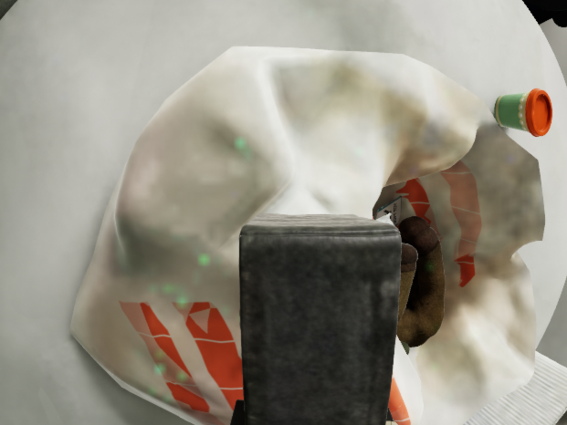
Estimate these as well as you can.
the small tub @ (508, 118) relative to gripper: 22.5cm to the right, 12.0cm up, 24.5cm forward.
